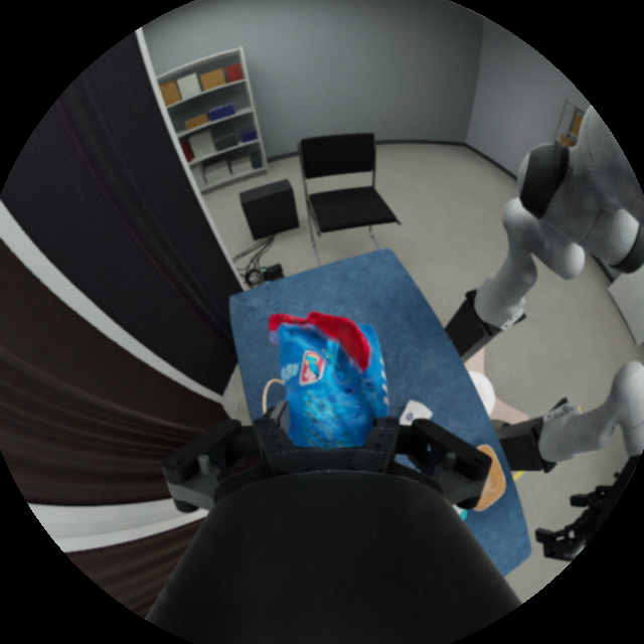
How much distance lies between the spot at 427,382 and the spot at 193,341, point to point? I need it in centimeters. Leave out the unit.
83.5
Depth to the spot at 177,374, please. I need it in centimeters. Leave out the unit.
77.0
Find the real distance, not the image one, between the spot at 381,339 and the spot at 95,349. I need it in centimeters. Leave out the unit.
75.5
Identify whichever of the spot at 427,382 and the spot at 95,349 lies farther from the camera.
spot at 427,382
Can you tell how far the spot at 463,483 is from the camera? I need it in centimeters. Leave out the unit.
6.8
camera to the spot at 193,341 distance pls
I need it in centimeters. Leave out the unit.
84.5
Checking: how far is the spot at 463,483 from the spot at 177,374? I need it in centimeters. Leave out the unit.
93.3
So how far away from us is the spot at 150,140 in this picture? I need it in centimeters. Leave out the unit.
38.8
